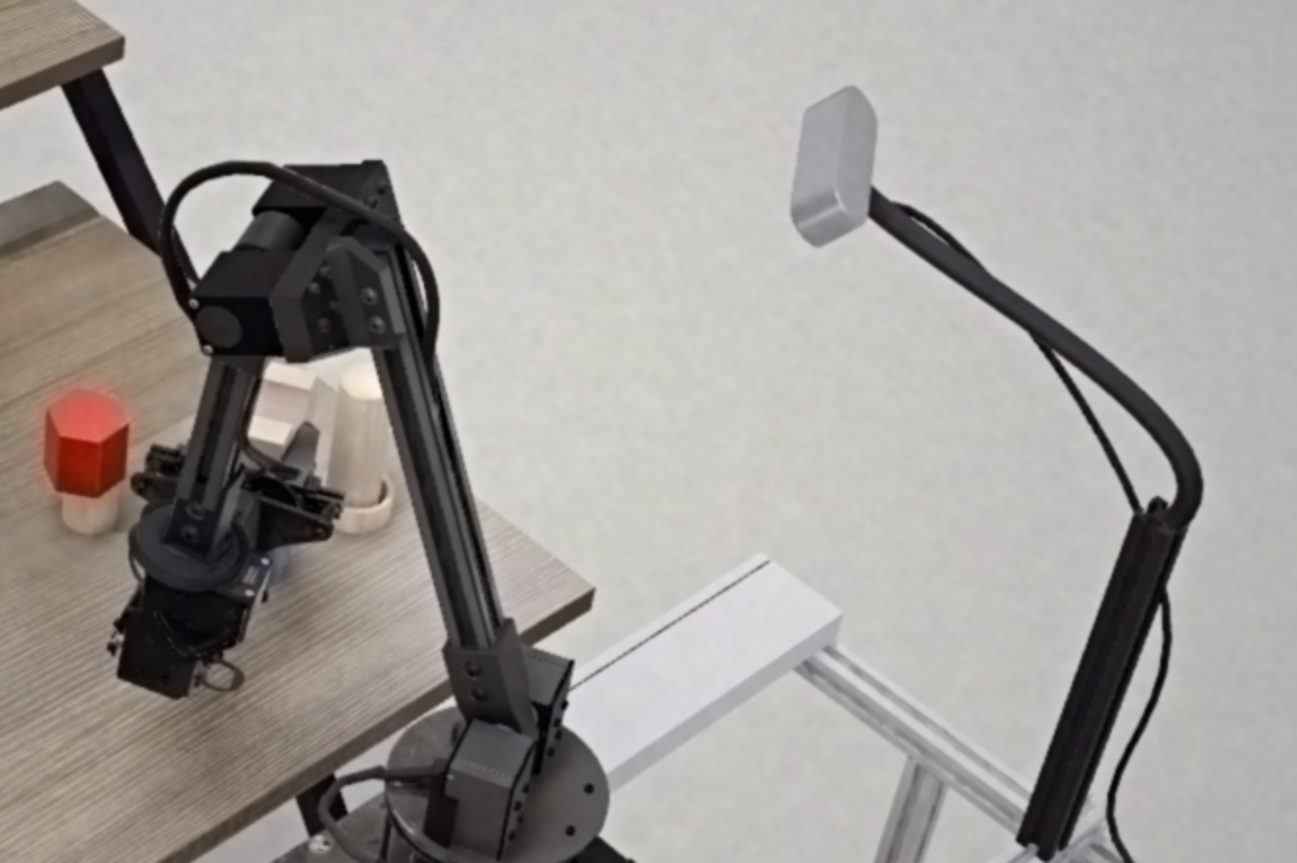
Does the red faceted block at (69, 463) measure less than 0.28 feet from side to side? Return a boolean. True
